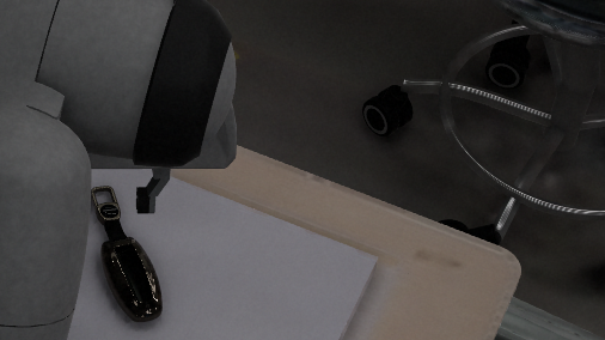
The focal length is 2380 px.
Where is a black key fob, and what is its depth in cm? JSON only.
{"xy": [121, 250], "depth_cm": 209.7}
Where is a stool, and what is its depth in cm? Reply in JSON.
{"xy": [562, 40], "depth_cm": 271.1}
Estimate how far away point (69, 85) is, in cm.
136.8
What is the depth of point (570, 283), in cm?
300.5
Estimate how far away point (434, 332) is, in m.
2.117
